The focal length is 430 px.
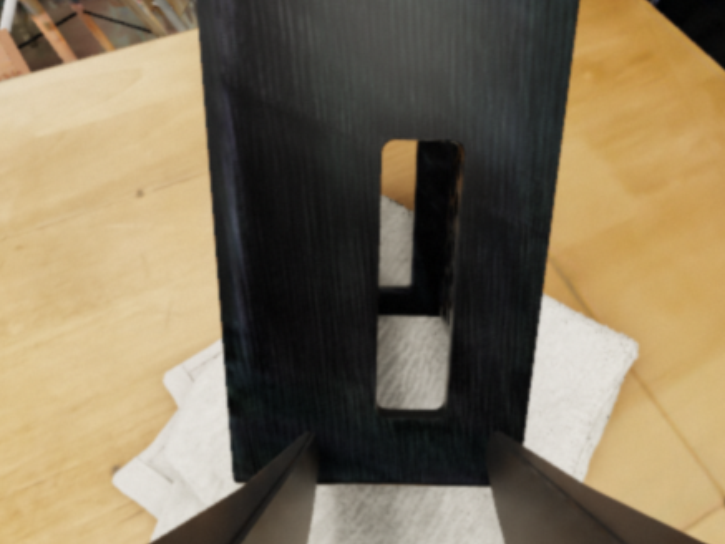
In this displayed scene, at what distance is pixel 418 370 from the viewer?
0.23 meters

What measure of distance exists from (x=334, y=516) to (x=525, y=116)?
0.19 metres

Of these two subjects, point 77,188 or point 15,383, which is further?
point 77,188

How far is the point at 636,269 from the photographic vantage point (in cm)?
26.2

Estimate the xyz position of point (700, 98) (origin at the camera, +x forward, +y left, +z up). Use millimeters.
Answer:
(319, -261, 134)

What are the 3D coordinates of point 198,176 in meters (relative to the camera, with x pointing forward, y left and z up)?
(0.302, 0.112, 0.066)

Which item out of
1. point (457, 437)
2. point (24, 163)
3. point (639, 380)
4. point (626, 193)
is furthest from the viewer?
point (24, 163)

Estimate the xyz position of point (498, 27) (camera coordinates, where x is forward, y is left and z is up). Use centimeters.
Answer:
(8.6, -2.8, 5.0)

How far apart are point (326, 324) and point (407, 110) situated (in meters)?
0.05

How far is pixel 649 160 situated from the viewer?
296 mm

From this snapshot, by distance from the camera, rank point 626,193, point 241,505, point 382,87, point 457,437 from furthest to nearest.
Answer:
point 626,193
point 457,437
point 382,87
point 241,505

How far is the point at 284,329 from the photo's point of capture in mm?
107

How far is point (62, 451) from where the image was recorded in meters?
0.23

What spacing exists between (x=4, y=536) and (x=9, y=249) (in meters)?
0.16

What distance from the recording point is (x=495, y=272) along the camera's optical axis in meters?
0.10

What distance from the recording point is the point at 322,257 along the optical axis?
0.10 meters

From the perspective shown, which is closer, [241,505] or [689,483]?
[241,505]

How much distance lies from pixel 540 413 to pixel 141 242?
0.26m

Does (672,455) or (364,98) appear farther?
(672,455)

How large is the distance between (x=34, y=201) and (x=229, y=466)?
0.23 metres

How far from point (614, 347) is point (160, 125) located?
33.4 centimetres

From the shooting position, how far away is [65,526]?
0.22 meters

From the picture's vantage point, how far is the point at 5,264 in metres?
0.28
